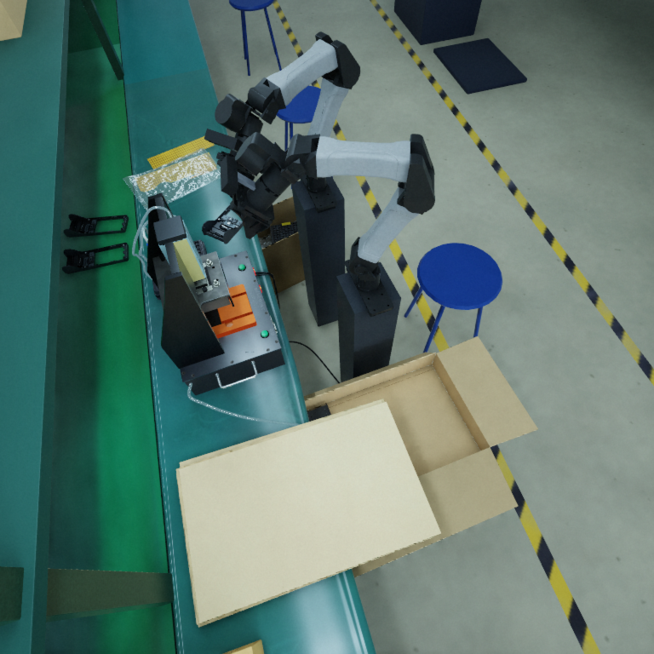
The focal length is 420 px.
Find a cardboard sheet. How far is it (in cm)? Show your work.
Location: (287, 540)
Edges: (189, 546), (412, 463)
Size in the image = √((412 − 189)² + (546 − 463)²) = 238 px
True size ≈ 48.5 cm
Distance = focal length × true size ÷ size in the image = 420 × 48.5 ÷ 238 = 85.6 cm
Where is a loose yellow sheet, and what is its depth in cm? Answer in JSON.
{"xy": [156, 159], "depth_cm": 153.0}
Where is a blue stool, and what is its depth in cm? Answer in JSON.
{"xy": [438, 271], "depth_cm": 159.1}
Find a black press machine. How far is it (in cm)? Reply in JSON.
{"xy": [220, 312], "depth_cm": 103.0}
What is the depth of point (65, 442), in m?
1.017
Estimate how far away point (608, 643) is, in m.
1.350
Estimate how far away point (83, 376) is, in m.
1.106
